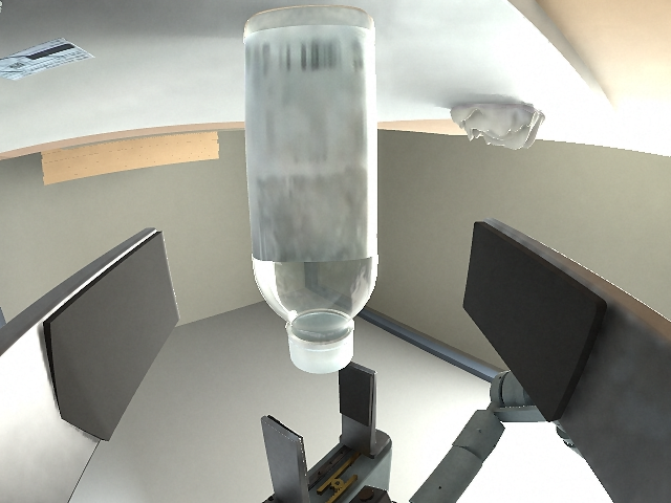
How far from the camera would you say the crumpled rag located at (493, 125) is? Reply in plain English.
From the viewpoint of this photo, the crumpled rag located at (493, 125) is 39.5 centimeters away.
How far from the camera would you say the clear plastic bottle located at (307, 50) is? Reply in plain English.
From the viewpoint of this photo, the clear plastic bottle located at (307, 50) is 12.1 centimeters away.
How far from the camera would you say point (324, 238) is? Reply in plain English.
From the viewpoint of this photo, point (324, 238) is 14.6 centimeters away.
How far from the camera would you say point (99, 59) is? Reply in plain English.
From the viewpoint of this photo, point (99, 59) is 13.8 centimeters away.
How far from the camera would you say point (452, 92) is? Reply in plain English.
From the viewpoint of this photo, point (452, 92) is 33.6 centimeters away.
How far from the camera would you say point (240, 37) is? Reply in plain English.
From the viewpoint of this photo, point (240, 37) is 15.3 centimeters away.
